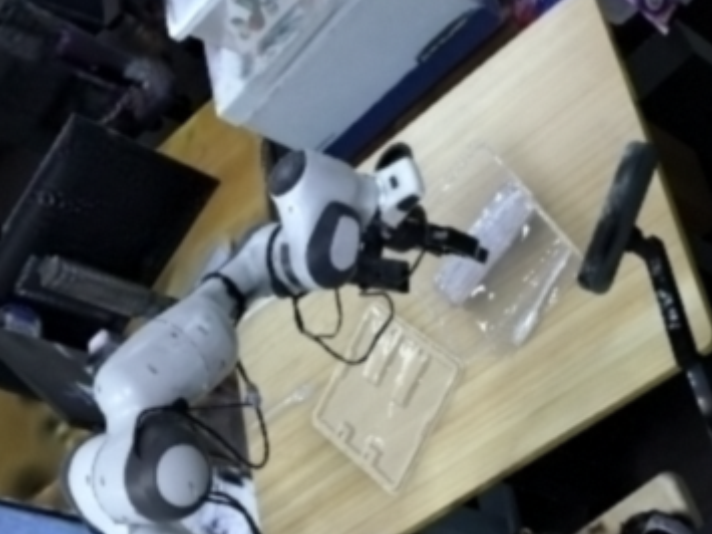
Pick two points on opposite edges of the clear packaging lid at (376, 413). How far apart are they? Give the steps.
Real size ≈ 23.3 cm
Edge pixels: (352, 459), (420, 331)
Size in pixels = √((420 - 352)² + (459 - 331)²) = 145 px
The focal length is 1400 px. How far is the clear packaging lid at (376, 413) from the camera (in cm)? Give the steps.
Distance = focal length · real size / size in pixels = 1400 · 23.3 / 145 = 225.0 cm
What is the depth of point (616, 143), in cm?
203.7
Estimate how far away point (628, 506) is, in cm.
195.2
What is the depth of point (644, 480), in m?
2.942
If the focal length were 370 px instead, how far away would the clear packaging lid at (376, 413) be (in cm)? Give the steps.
Distance = focal length · real size / size in pixels = 370 · 23.3 / 145 = 59.5 cm
